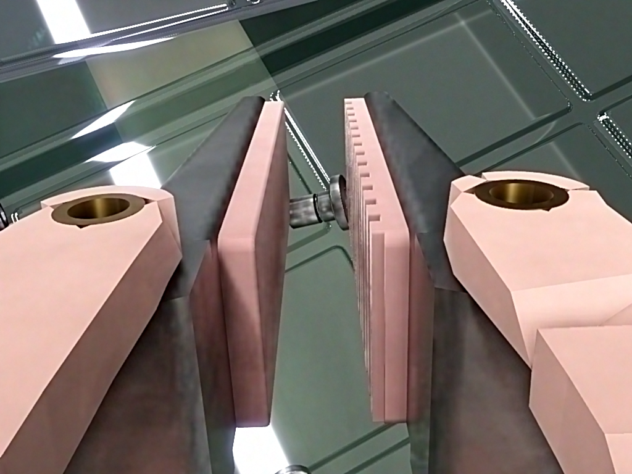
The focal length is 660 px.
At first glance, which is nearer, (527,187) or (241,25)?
(527,187)

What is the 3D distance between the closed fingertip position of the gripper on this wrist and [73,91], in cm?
10.0

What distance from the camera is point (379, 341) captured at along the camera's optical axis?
5.8 cm

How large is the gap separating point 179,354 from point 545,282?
2.3 centimetres

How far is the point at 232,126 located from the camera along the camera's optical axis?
86 mm

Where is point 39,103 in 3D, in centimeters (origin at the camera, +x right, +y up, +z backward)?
(-7.4, 3.6, -17.6)

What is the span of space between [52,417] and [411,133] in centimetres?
6.1

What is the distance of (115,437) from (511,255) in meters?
0.029

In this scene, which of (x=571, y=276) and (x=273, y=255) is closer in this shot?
(x=571, y=276)

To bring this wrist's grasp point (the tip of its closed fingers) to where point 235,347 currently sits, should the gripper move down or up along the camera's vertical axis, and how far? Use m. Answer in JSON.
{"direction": "down", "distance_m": 0.022}

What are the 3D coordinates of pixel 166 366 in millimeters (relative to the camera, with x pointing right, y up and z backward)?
(-10, -8, -43)

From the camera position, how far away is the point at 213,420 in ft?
0.160

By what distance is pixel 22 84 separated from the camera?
0.586 ft

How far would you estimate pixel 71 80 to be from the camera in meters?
0.179

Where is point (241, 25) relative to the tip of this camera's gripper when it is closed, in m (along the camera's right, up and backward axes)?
(-0.021, 0.047, -0.078)

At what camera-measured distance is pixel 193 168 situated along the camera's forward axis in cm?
6.9

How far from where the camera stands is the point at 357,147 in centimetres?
7.8

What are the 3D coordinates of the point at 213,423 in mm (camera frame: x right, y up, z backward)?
(-8, -14, -48)

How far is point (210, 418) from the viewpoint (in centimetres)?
4.8

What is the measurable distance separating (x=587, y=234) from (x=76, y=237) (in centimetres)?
2.9

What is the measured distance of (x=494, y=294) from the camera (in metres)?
0.034

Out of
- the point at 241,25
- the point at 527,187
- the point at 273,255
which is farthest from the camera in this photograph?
the point at 241,25

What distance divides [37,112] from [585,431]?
178 mm

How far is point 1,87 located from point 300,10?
0.278ft

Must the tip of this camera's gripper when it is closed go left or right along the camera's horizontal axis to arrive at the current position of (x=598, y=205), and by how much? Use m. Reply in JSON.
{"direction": "right", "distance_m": 0.017}

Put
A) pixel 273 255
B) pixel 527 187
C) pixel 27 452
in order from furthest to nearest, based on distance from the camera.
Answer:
pixel 273 255 > pixel 527 187 > pixel 27 452

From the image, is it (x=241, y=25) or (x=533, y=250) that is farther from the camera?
(x=241, y=25)
